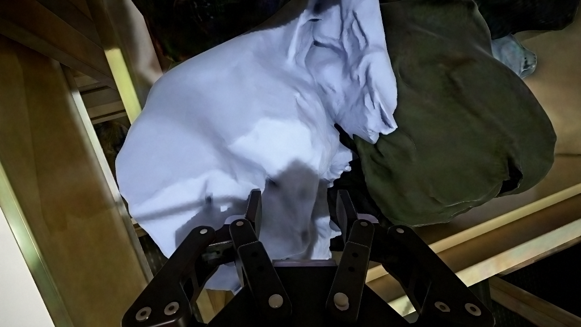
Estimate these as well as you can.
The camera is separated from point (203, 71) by 23.1 centimeters.
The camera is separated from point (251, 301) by 10.3 centimeters.
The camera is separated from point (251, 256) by 11.6 centimeters.
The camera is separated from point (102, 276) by 27.4 centimeters.
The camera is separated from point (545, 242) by 25.9 centimeters.
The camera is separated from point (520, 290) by 71.2 centimeters.
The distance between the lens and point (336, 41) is 25.9 centimeters.
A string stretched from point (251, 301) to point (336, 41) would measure 24.7 centimeters.
